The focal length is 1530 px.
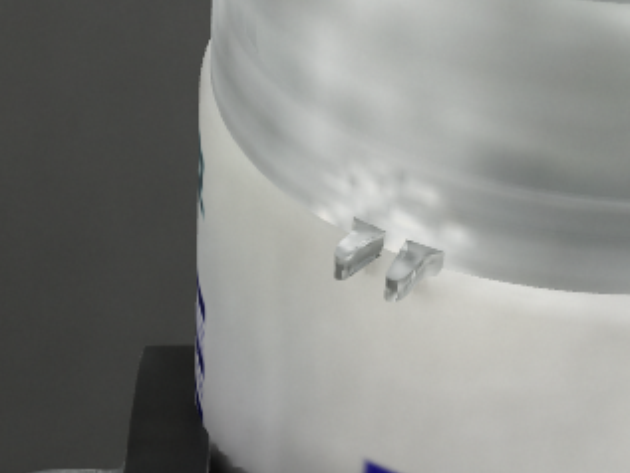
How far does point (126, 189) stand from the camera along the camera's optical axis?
1.315 ft

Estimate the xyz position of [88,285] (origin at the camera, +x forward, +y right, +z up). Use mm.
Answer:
(373, -56, -12)

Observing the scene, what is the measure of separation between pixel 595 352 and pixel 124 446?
24.1cm

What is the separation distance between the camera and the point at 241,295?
12.3 centimetres

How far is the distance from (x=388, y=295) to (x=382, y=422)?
16mm

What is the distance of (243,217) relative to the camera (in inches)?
4.65

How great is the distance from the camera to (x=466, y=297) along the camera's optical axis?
0.349 feet

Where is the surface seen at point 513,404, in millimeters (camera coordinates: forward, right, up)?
(111, 14, -12)

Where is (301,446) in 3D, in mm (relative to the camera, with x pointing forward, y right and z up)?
(124, -1, -17)

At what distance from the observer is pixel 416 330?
4.32 inches

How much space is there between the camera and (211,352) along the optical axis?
13.3cm

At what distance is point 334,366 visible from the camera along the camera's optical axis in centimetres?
11.6

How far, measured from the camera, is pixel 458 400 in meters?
0.11

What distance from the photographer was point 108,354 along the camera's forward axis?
0.36 metres
